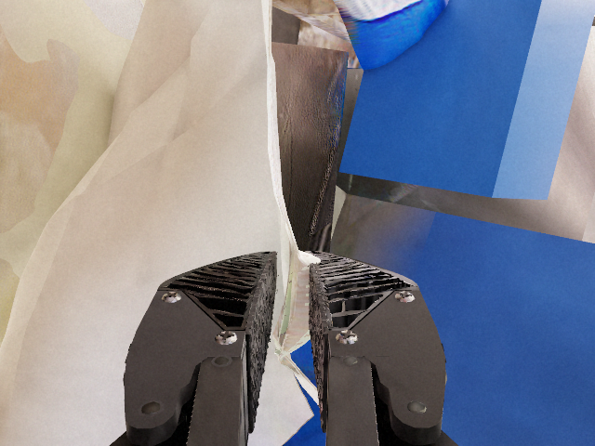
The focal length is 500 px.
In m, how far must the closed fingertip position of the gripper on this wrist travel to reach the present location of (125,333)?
0.112

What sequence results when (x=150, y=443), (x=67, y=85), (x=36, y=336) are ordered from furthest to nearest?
(x=67, y=85) > (x=36, y=336) > (x=150, y=443)

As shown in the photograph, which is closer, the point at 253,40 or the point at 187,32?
the point at 253,40

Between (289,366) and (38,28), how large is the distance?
375 millimetres

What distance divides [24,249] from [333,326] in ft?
1.321

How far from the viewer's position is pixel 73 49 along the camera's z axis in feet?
1.408

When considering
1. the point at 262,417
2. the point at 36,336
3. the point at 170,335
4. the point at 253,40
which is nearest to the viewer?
the point at 170,335

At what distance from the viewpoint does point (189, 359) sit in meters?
0.098

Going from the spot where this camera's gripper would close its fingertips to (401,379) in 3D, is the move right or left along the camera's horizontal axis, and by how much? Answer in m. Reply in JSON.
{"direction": "right", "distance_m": 0.021}

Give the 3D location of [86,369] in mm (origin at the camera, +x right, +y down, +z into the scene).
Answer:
(-105, 73, 250)

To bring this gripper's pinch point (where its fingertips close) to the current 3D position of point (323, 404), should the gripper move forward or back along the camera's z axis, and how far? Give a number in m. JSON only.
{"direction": "back", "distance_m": 0.064}

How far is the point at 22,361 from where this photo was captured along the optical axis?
28.9cm

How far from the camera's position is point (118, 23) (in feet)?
1.508

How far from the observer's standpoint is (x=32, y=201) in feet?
1.397

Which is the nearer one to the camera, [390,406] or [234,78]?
[390,406]

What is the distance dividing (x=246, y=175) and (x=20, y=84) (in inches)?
10.83

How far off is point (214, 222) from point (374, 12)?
0.857m

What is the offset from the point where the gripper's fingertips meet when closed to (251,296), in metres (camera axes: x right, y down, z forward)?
(-0.009, 0.004, -0.054)

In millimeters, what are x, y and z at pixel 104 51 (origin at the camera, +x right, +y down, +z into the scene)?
(-174, -155, 452)

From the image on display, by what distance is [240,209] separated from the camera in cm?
22.3

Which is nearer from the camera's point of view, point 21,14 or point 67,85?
point 21,14

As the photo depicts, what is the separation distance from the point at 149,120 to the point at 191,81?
54mm

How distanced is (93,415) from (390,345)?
7.29 inches

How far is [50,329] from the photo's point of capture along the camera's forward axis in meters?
0.285

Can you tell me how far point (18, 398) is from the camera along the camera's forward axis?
27.9 centimetres

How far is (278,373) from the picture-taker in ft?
0.616

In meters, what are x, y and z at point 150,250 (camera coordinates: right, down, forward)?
(-0.078, 0.015, 0.266)
